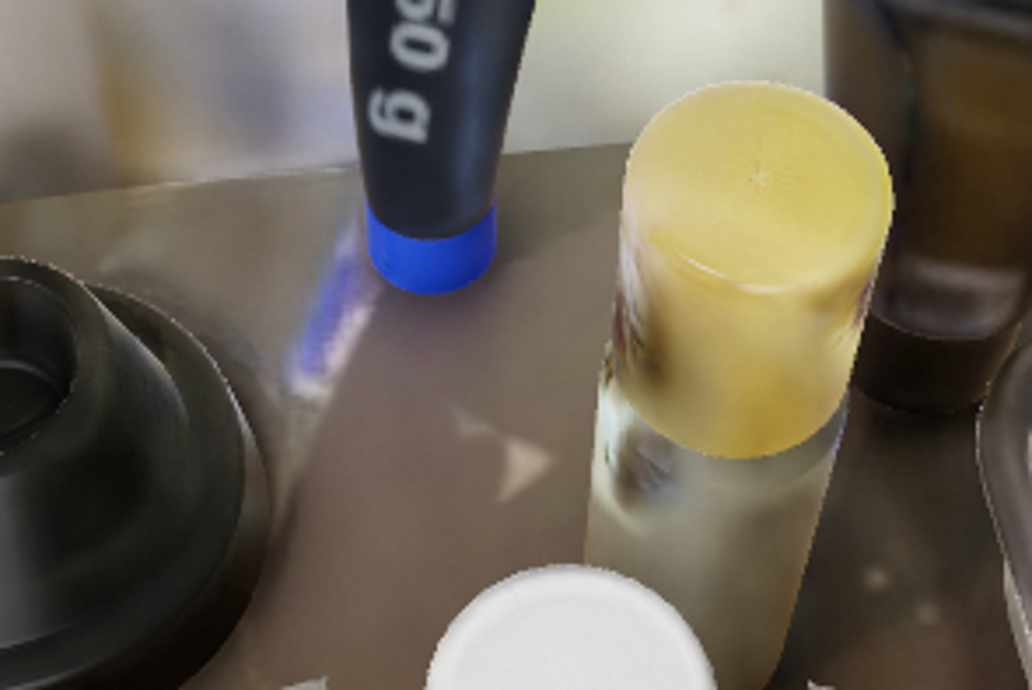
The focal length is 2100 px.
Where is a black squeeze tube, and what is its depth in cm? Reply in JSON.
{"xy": [432, 99], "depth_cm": 32.8}
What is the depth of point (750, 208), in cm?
23.3
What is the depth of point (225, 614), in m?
0.322
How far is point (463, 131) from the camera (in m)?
0.333
